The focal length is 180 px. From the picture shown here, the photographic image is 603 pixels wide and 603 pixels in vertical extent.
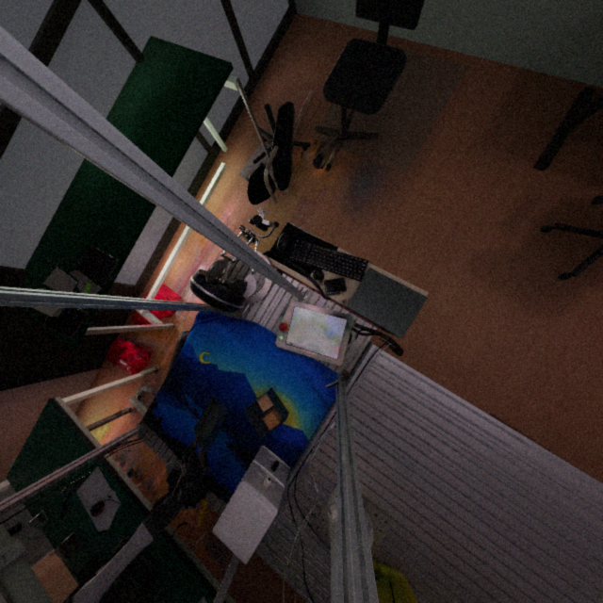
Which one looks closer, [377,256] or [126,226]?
[126,226]

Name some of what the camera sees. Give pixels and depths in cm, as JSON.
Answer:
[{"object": "white teach pendant tablet", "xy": [314, 328], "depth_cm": 85.1}, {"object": "black keyboard", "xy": [306, 249], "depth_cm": 90.8}]

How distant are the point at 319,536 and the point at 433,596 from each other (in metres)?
0.432

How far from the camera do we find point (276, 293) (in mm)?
952

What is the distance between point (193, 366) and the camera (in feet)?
3.267

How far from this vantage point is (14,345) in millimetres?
1371

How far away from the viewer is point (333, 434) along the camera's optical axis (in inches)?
30.56

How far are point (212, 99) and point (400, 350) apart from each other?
1.749 meters

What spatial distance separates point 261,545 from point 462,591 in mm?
761

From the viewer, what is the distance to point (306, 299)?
911 mm

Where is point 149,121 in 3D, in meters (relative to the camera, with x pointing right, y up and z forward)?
(-0.956, 1.133, 1.160)

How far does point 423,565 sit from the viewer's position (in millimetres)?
687

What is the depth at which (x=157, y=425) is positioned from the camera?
1012 millimetres

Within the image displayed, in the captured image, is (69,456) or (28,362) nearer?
(69,456)

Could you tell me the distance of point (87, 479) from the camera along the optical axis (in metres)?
1.076

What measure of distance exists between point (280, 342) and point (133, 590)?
1.500 metres

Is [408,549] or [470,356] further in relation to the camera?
[470,356]

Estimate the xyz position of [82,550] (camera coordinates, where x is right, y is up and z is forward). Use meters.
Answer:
(-1.247, -1.419, 1.052)
